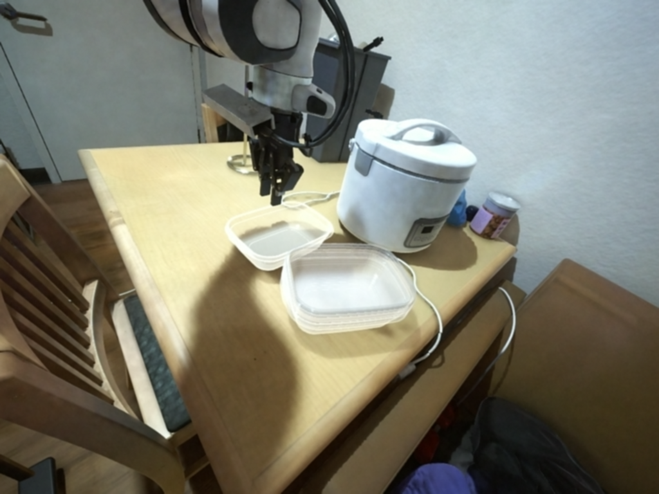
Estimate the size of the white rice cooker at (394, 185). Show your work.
True size ~ 28.4 cm
Edges: (364, 241), (431, 120)
Apparent size = sqrt((431 - 364)**2 + (241 - 120)**2) = 138 px
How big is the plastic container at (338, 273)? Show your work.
True size ~ 21.0 cm
Edges: (283, 279), (411, 279)
Apparent size = 411 - 283 = 128 px
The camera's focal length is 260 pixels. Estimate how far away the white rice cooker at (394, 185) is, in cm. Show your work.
Distance from the camera = focal length * true size / apparent size = 260 * 28.4 / 138 = 53.5 cm
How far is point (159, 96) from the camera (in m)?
1.880
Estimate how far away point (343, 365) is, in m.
0.391
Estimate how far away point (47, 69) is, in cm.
148.3
